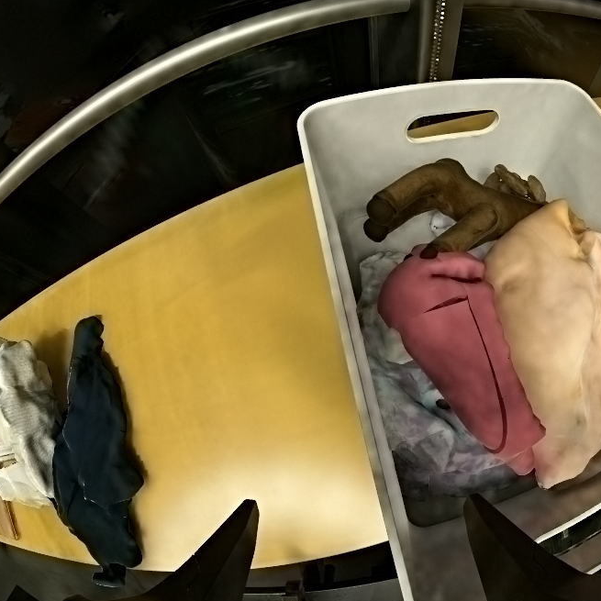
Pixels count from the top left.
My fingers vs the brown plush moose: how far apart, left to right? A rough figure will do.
Right: 11 centimeters
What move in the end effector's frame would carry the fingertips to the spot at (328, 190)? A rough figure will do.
Left: 2 centimeters, up: 12 centimeters, forward: 25 centimeters
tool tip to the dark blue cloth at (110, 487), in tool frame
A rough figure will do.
Left: 26 centimeters, down: 17 centimeters, forward: 11 centimeters
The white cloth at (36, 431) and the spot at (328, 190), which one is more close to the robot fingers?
The spot at (328, 190)
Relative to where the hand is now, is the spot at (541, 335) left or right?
Right
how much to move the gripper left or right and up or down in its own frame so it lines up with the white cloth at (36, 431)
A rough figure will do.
Left: 38 centimeters, down: 13 centimeters
